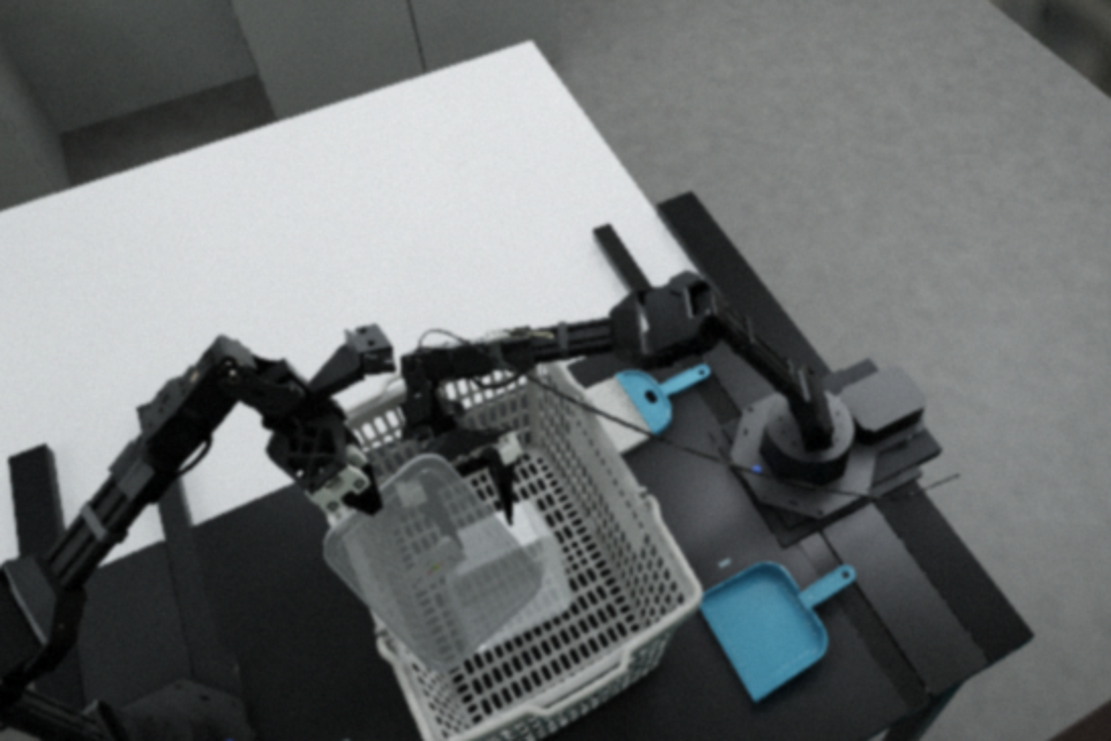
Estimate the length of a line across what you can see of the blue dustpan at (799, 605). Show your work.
Physical size ≈ 19.9 cm
Edge pixels: (724, 650), (854, 574)
Size in pixels = √((854 - 724)² + (650 - 574)²) = 151 px
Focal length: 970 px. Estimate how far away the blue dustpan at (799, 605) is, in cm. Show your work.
Depth = focal length · physical size / size in pixels = 970 · 19.9 / 151 = 127.8 cm
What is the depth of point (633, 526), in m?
1.197
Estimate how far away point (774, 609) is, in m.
1.298
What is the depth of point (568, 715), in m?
1.175
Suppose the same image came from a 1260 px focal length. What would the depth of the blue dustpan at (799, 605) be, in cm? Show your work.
Depth = focal length · physical size / size in pixels = 1260 · 19.9 / 151 = 166.1 cm
